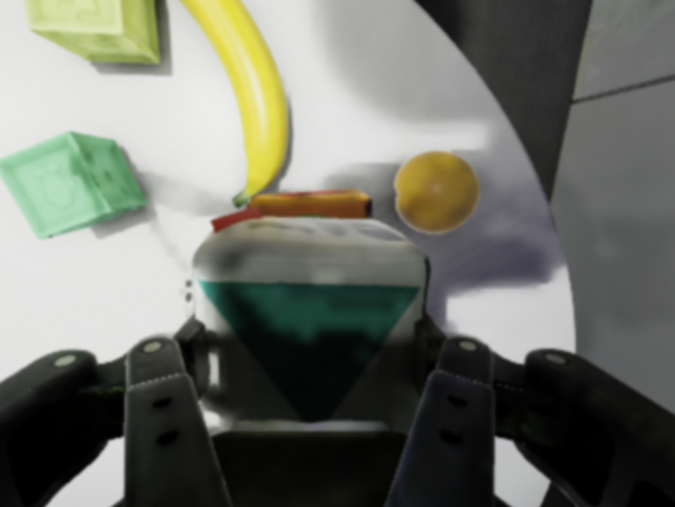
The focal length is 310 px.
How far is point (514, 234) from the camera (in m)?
0.28
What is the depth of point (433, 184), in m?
0.21
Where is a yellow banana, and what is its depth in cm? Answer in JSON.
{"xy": [231, 22], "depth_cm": 19.9}
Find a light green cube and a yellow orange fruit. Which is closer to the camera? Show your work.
Light green cube: at (78, 5), depth ≈ 17.9 cm
Yellow orange fruit: at (435, 206), depth ≈ 21.5 cm
Compare the depths: 17.9 < 21.5
Closer: light green cube
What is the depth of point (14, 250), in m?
0.26
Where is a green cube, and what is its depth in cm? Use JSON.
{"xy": [47, 177], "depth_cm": 20.2}
